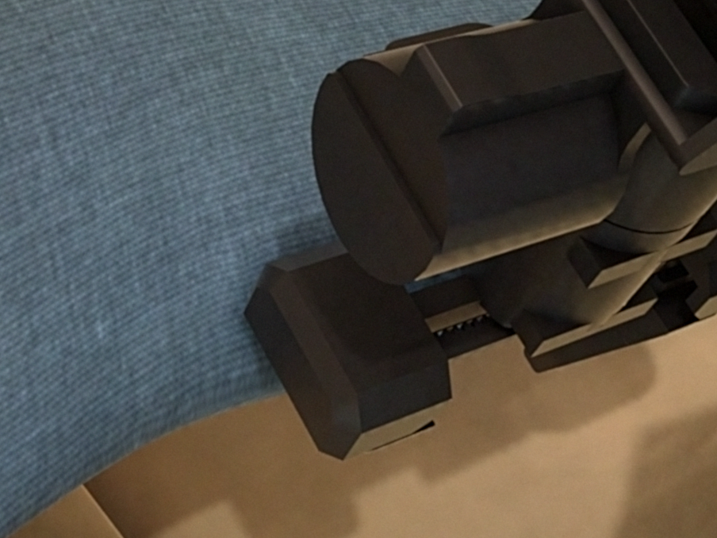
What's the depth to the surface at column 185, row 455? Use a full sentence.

The surface at column 185, row 455 sits 717 mm from the camera.

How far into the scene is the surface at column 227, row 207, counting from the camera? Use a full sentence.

As far as I can tell, the surface at column 227, row 207 is 497 mm from the camera.

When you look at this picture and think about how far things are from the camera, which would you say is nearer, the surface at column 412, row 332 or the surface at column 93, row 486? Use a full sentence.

In this photo, of the surface at column 412, row 332 and the surface at column 93, row 486, the one closer to the camera is the surface at column 412, row 332.

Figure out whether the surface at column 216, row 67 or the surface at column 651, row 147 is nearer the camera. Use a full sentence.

Comparing the surface at column 651, row 147 and the surface at column 216, row 67, the smaller distance from the camera belongs to the surface at column 651, row 147.

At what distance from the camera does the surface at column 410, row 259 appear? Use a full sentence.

Looking through the camera, the surface at column 410, row 259 is about 383 mm away.

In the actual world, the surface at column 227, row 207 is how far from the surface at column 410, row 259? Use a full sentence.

Measured in 3D, the distance from the surface at column 227, row 207 to the surface at column 410, row 259 is 127 mm.

